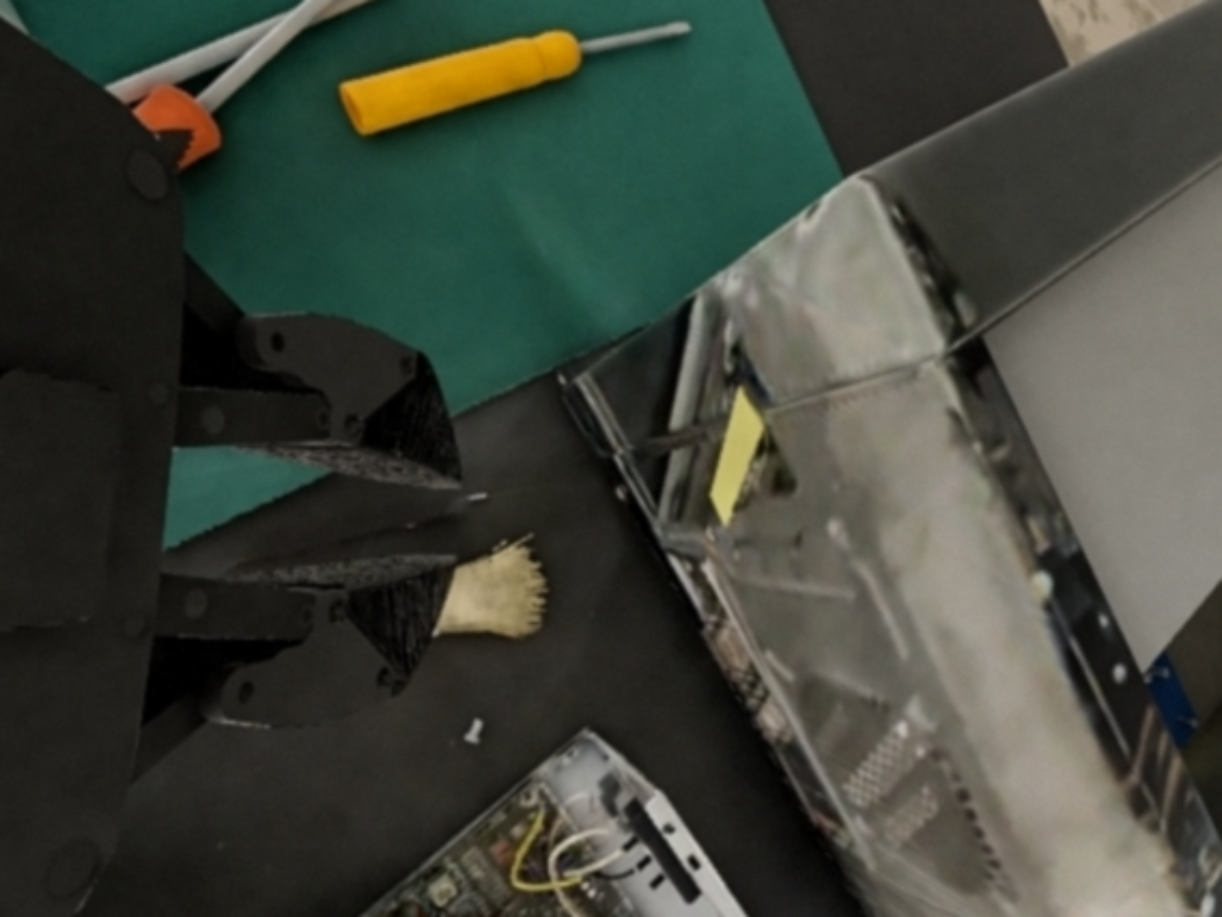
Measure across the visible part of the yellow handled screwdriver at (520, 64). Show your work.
Physical span ≈ 16.2 cm
Endpoints: (346, 111), (680, 23)
Apparent span = √((680 − 346)² + (111 − 23)²) = 345 px
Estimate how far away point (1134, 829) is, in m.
0.152
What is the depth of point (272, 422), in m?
0.109
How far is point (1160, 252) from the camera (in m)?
0.176
